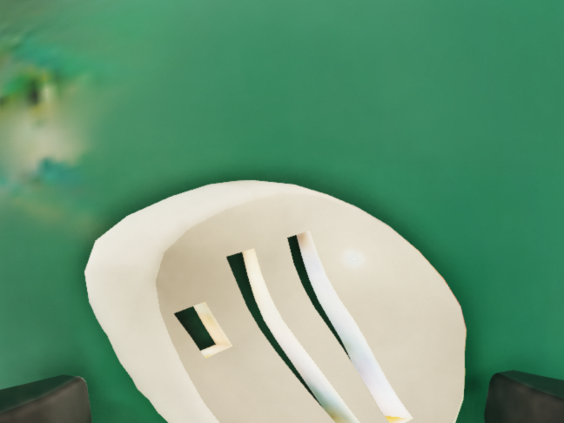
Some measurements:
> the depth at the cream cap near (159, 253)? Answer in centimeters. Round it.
The estimated depth of the cream cap near (159, 253) from the camera is 6 centimetres.
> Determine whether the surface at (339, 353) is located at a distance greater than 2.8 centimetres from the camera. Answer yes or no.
yes
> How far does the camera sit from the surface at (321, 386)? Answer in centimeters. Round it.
Relative to the camera, the surface at (321, 386) sits at a depth of 7 centimetres.
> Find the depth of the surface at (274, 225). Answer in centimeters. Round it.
The distance from the camera to the surface at (274, 225) is 7 centimetres.
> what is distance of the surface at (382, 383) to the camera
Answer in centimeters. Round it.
Looking through the camera, the surface at (382, 383) is about 7 centimetres away.
